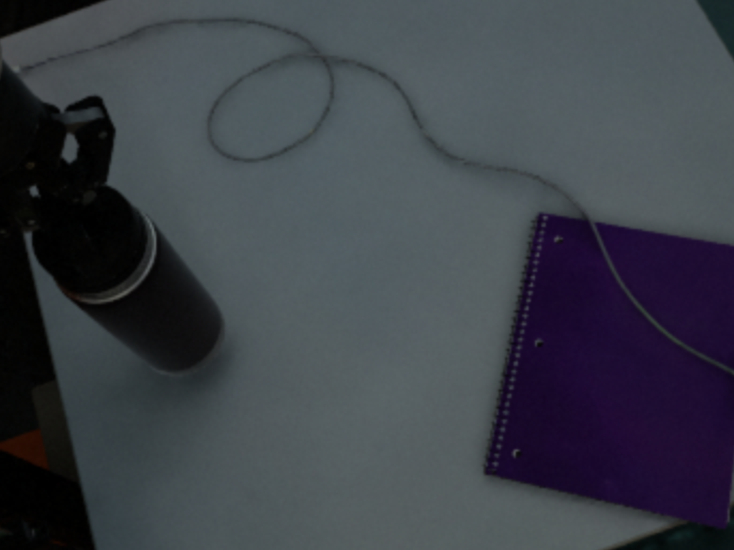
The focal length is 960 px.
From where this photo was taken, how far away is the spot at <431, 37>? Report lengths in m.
roughly 1.049 m
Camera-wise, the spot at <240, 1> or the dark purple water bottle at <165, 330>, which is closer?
the dark purple water bottle at <165, 330>
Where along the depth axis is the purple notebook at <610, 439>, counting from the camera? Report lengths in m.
roughly 0.858 m
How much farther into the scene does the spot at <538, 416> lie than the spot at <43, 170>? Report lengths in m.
roughly 0.296 m
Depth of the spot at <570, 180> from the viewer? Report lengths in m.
roughly 0.969 m
